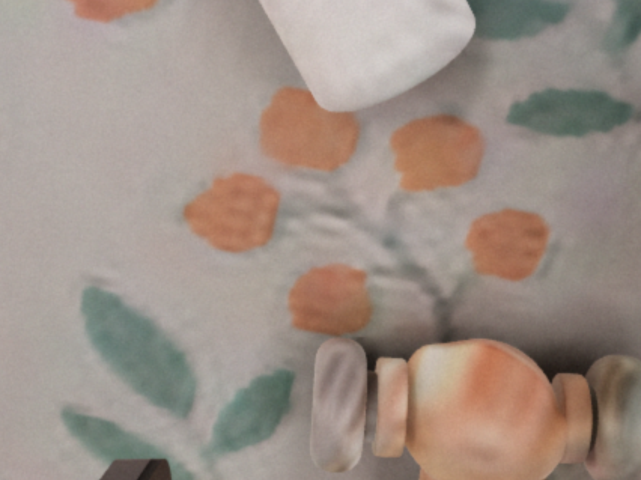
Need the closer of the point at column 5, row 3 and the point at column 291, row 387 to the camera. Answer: The point at column 5, row 3.
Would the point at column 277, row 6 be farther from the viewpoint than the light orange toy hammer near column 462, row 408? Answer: No.
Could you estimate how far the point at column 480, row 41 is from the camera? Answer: Roughly 0.211 m.
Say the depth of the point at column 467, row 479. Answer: Roughly 0.233 m.
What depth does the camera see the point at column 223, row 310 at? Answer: Roughly 0.251 m.
